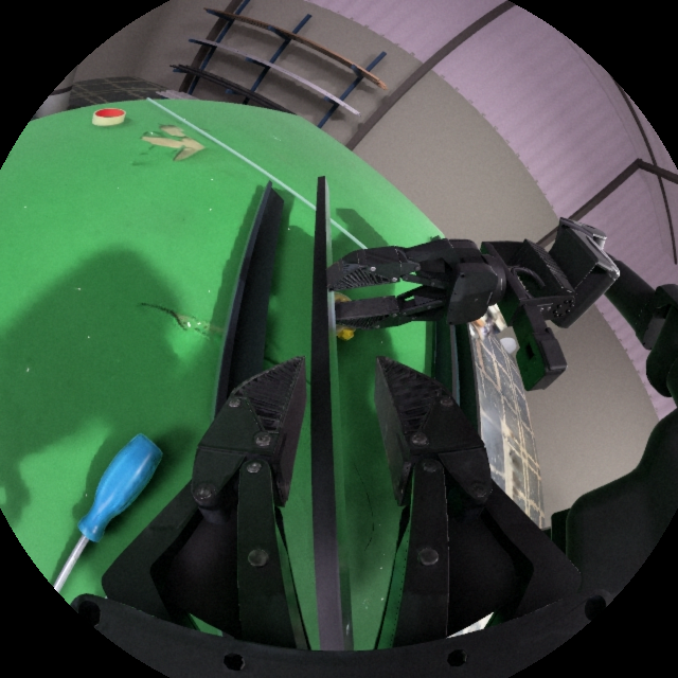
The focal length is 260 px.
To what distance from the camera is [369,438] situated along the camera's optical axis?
0.980ft

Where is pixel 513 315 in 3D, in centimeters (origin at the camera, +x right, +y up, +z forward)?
(17.4, 2.4, 22.0)

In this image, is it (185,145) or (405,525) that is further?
(185,145)

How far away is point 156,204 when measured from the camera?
0.876ft

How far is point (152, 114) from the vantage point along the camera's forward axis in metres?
0.358

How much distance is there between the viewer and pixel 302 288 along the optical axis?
14.34 inches

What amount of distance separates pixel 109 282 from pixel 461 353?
65.3 cm

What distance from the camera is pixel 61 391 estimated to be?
0.397 feet

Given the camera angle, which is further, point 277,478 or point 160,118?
point 160,118

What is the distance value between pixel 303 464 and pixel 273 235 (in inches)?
12.35

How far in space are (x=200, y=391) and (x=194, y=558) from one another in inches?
7.59

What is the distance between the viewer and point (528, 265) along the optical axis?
0.244 metres

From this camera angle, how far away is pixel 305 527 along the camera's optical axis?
0.196 meters

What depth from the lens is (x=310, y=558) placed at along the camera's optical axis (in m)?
0.179

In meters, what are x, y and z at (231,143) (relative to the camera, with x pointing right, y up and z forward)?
(-0.269, 0.488, 0.485)

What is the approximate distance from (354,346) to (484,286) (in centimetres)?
20.0

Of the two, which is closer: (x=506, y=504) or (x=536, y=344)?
(x=506, y=504)
